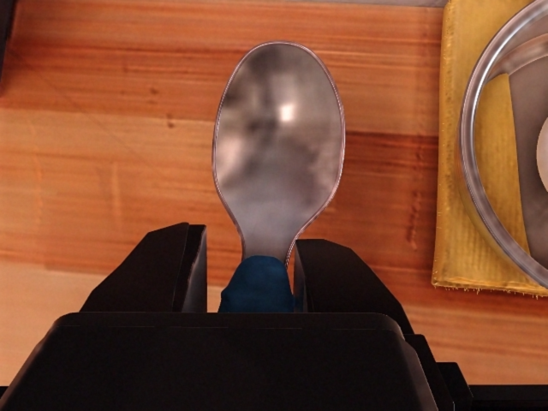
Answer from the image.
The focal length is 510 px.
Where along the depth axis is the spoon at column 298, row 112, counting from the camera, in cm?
12.1 cm
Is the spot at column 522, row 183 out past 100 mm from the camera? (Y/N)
Y
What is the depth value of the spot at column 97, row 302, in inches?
3.1 in
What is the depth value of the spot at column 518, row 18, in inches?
5.8 in
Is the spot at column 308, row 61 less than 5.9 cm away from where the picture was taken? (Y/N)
N
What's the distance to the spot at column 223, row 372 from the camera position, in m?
0.033 m
